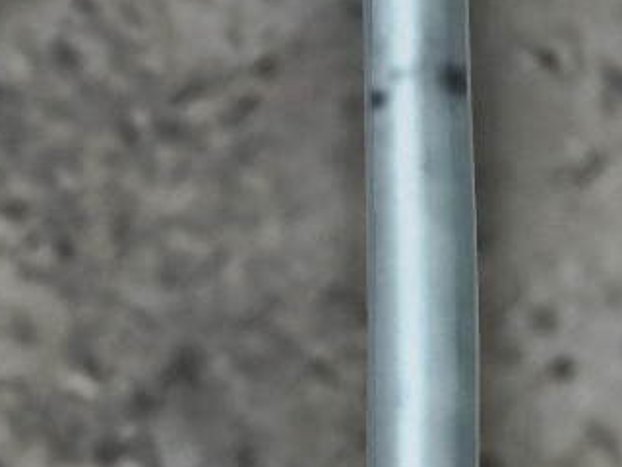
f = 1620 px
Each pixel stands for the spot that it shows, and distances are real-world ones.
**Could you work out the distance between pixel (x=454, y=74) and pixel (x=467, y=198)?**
~0.7 inches.

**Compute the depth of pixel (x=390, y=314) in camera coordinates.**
~8.4 inches.

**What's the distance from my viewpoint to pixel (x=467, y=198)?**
~8.6 inches.

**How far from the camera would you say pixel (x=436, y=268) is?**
~8.4 inches.

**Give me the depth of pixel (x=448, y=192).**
~8.5 inches.

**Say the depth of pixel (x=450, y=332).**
~8.4 inches.

